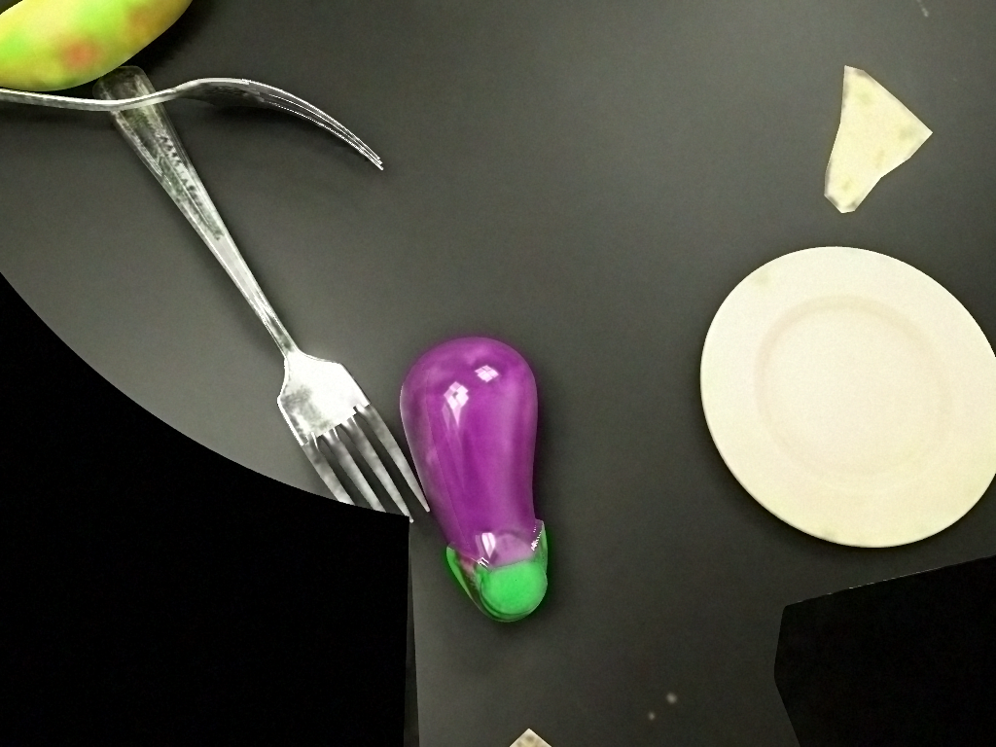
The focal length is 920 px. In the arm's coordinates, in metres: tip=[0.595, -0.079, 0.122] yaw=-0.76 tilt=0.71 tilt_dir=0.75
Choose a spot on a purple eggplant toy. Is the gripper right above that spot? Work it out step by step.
Purple eggplant toy: at (472, 428)
Where the gripper would land: (471, 643)
Offset right in the picture ~ -0.001 m
Offset up in the picture ~ 0.056 m
Picture right, in the arm's axes = (cos(yaw), sin(yaw)) = (cos(-0.76), sin(-0.76)) = (0.725, -0.689)
Picture up, in the arm's axes = (-sin(yaw), cos(yaw)) = (0.689, 0.725)
Move = offset right * picture right + offset up * picture up = -0.001 * (0.725, -0.689) + 0.056 * (0.689, 0.725) = (0.038, 0.041) m
Goal = tip + move = (0.595, -0.079) + (0.038, 0.041) = (0.633, -0.038) m
Length of the move = sqrt(0.038**2 + 0.041**2) = 0.056 m
Lined up (within 0.02 m)? 0.056 >= 0.02, so no
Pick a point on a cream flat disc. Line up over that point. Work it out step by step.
Cream flat disc: at (869, 430)
Where the gripper would land: (471, 643)
Offset right in the picture ~ 0.123 m
Offset up in the picture ~ 0.063 m
Picture right, in the arm's axes = (cos(yaw), sin(yaw)) = (cos(-0.76), sin(-0.76)) = (0.725, -0.689)
Picture up, in the arm's axes = (-sin(yaw), cos(yaw)) = (0.689, 0.725)
Move = offset right * picture right + offset up * picture up = 0.123 * (0.725, -0.689) + 0.063 * (0.689, 0.725) = (0.133, -0.039) m
Goal = tip + move = (0.595, -0.079) + (0.133, -0.039) = (0.728, -0.118) m
Length of the move = sqrt(0.133**2 + (-0.039)**2) = 0.139 m
Already lined up (within 0.02 m)? 0.139 >= 0.02, so no
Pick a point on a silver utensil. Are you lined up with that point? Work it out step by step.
Silver utensil: at (249, 89)
Where the gripper would land: (471, 643)
Offset right in the picture ~ -0.072 m
Offset up in the picture ~ 0.172 m
Picture right, in the arm's axes = (cos(yaw), sin(yaw)) = (cos(-0.76), sin(-0.76)) = (0.725, -0.689)
Picture up, in the arm's axes = (-sin(yaw), cos(yaw)) = (0.689, 0.725)
Move = offset right * picture right + offset up * picture up = -0.072 * (0.725, -0.689) + 0.172 * (0.689, 0.725) = (0.066, 0.174) m
Goal = tip + move = (0.595, -0.079) + (0.066, 0.174) = (0.661, 0.095) m
Length of the move = sqrt(0.066**2 + 0.174**2) = 0.186 m
Lined up (within 0.02 m)? 0.186 >= 0.02, so no
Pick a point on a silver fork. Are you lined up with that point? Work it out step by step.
Silver fork: at (320, 408)
Where the gripper would land: (471, 643)
Offset right in the picture ~ -0.046 m
Offset up in the picture ~ 0.070 m
Picture right, in the arm's axes = (cos(yaw), sin(yaw)) = (cos(-0.76), sin(-0.76)) = (0.725, -0.689)
Picture up, in the arm's axes = (-sin(yaw), cos(yaw)) = (0.689, 0.725)
Move = offset right * picture right + offset up * picture up = -0.046 * (0.725, -0.689) + 0.070 * (0.689, 0.725) = (0.015, 0.082) m
Goal = tip + move = (0.595, -0.079) + (0.015, 0.082) = (0.610, 0.003) m
Length of the move = sqrt(0.015**2 + 0.082**2) = 0.083 m
Lined up (within 0.02 m)? 0.083 >= 0.02, so no
